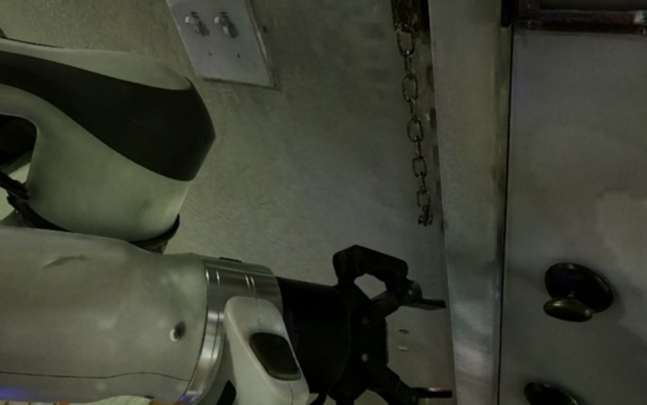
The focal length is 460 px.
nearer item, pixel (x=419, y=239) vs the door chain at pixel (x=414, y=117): the door chain at pixel (x=414, y=117)
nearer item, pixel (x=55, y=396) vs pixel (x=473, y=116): pixel (x=55, y=396)
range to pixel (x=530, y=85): 31.2 centimetres
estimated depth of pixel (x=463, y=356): 54.5 centimetres
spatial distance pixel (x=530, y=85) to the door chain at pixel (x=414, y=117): 8.8 centimetres
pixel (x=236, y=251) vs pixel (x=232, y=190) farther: pixel (x=236, y=251)
